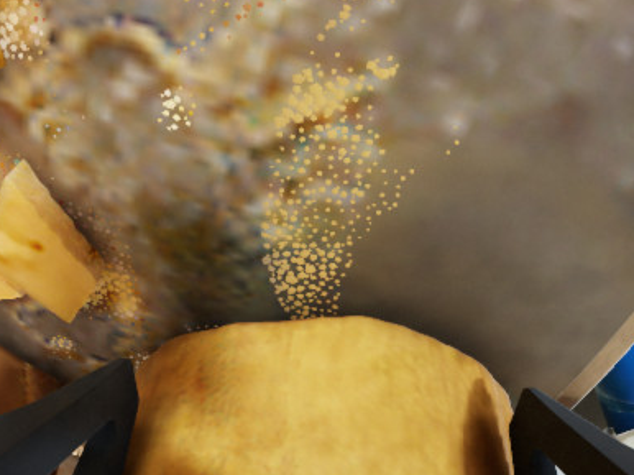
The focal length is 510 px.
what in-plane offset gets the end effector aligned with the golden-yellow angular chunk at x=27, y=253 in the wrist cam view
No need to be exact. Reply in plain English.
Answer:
Slide 3 inches left and 1 inch up.
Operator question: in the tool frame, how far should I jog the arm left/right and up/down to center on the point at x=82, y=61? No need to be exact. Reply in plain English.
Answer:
It's 2 inches left and 3 inches up in the gripper's frame.
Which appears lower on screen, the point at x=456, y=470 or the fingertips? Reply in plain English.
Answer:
The point at x=456, y=470 is lower in the picture.
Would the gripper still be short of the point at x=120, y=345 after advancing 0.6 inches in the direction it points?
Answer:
Yes
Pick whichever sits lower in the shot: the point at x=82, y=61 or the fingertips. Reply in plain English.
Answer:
In the shot, the fingertips appear lower than the point at x=82, y=61.
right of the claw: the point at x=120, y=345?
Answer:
No
